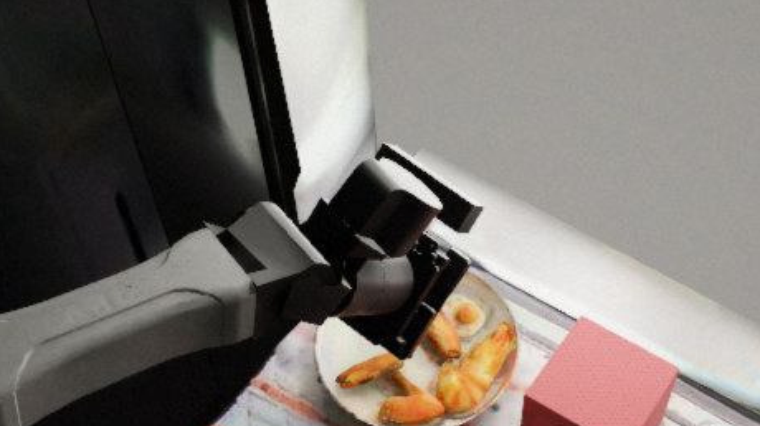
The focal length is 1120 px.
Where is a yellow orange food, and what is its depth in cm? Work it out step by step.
Pixel: (458, 400)
Edges: (437, 400), (508, 350)
Apparent size = sqrt((508 - 437)^2 + (400 - 350)^2) = 87 px
Actual size: about 8.4 cm
Distance from the camera = focal length * actual size / apparent size = 1120 * 8.4 / 87 = 108.1 cm
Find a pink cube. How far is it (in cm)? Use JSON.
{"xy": [603, 393], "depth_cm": 95.5}
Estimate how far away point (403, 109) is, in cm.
122.6
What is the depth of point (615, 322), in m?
1.14
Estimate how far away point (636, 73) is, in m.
0.99
